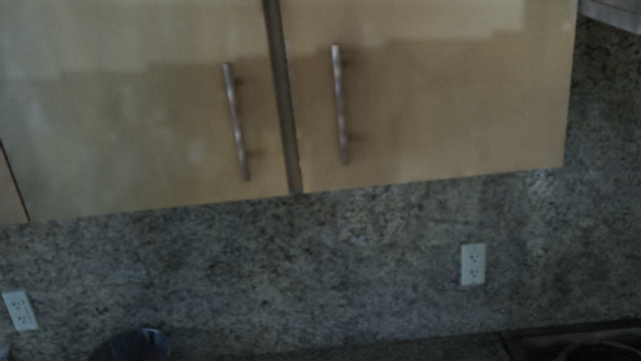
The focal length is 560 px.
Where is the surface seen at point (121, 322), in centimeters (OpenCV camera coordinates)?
(-48.1, 34.3, 136.4)

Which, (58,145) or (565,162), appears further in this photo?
(565,162)

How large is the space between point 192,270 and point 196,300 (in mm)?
86

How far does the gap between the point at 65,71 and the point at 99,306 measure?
72.5 centimetres

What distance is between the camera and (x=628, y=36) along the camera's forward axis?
1.105m

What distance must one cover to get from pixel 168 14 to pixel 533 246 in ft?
3.146

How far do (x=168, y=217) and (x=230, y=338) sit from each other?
0.362 meters

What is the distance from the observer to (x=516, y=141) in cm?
86.9

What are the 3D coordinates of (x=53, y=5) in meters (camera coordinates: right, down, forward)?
(-0.361, -0.237, 0.762)

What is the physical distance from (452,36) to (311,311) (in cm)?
80.0

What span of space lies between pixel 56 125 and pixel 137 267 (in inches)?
21.38

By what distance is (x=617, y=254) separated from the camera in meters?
1.321

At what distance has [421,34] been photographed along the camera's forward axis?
2.607 feet

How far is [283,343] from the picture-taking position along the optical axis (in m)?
1.407

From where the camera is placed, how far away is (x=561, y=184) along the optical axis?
1239mm

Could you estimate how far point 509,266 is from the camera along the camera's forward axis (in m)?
1.327

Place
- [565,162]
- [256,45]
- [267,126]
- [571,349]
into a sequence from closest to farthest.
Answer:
1. [256,45]
2. [267,126]
3. [565,162]
4. [571,349]

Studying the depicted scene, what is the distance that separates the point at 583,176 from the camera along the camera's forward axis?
48.53 inches

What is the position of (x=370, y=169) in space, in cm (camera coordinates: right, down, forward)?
(7.8, -1.6, 88.2)

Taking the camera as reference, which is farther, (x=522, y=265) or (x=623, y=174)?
(x=522, y=265)

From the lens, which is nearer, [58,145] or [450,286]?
[58,145]

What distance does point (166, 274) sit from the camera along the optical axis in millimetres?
1310

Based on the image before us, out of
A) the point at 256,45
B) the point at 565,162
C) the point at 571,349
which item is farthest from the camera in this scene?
the point at 571,349
